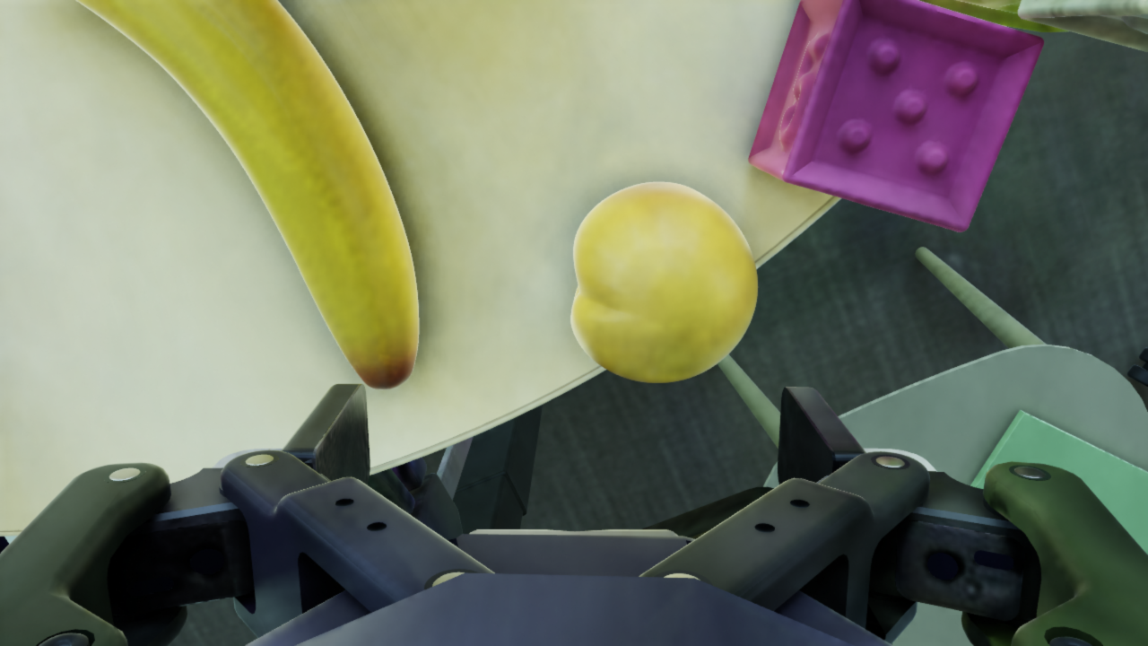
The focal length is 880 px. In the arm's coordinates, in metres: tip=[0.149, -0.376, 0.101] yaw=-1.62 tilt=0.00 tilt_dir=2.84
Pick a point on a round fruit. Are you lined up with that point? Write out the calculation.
Round fruit: at (663, 319)
Spot straight below the gripper: (572, 318)
Error right in the picture: about 0.026 m
Error up in the picture: about 0.006 m
Picture right, in the arm's axes = (cos(yaw), sin(yaw)) = (cos(-1.62), sin(-1.62)) = (-0.049, -0.999)
Picture up, in the arm's axes = (-sin(yaw), cos(yaw)) = (0.999, -0.049)
Move = error right * picture right + error up * picture up = 0.026 * (-0.049, -0.999) + 0.006 * (0.999, -0.049) = (0.005, -0.026) m
New position = tip + move = (0.149, -0.376) + (0.005, -0.026) = (0.154, -0.402) m
Distance to move = sqrt(0.005^2 + (-0.026)^2) = 0.026 m
Lined up (within 0.02 m)? 0.026 >= 0.02, so no
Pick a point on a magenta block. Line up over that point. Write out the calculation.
Magenta block: at (886, 101)
Spot straight below the gripper: (572, 318)
Error right in the picture: about 0.086 m
Error up in the picture: about 0.065 m
Picture right, in the arm's axes = (cos(yaw), sin(yaw)) = (cos(-1.62), sin(-1.62)) = (-0.049, -0.999)
Picture up, in the arm's axes = (-sin(yaw), cos(yaw)) = (0.999, -0.049)
Move = error right * picture right + error up * picture up = 0.086 * (-0.049, -0.999) + 0.065 * (0.999, -0.049) = (0.061, -0.089) m
New position = tip + move = (0.149, -0.376) + (0.061, -0.089) = (0.210, -0.465) m
Distance to move = sqrt(0.061^2 + (-0.089)^2) = 0.108 m
Lined up before the move (within 0.02 m)? 0.108 >= 0.02, so no
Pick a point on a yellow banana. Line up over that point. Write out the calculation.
Yellow banana: at (350, 193)
Spot straight below the gripper: (572, 318)
Error right in the picture: about -0.067 m
Error up in the picture: about 0.039 m
Picture right, in the arm's axes = (cos(yaw), sin(yaw)) = (cos(-1.62), sin(-1.62)) = (-0.049, -0.999)
Picture up, in the arm's axes = (-sin(yaw), cos(yaw)) = (0.999, -0.049)
Move = error right * picture right + error up * picture up = -0.067 * (-0.049, -0.999) + 0.039 * (0.999, -0.049) = (0.042, 0.065) m
New position = tip + move = (0.149, -0.376) + (0.042, 0.065) = (0.191, -0.311) m
Distance to move = sqrt(0.042^2 + 0.065^2) = 0.077 m
Lined up before the move (within 0.02 m)? 0.077 >= 0.02, so no
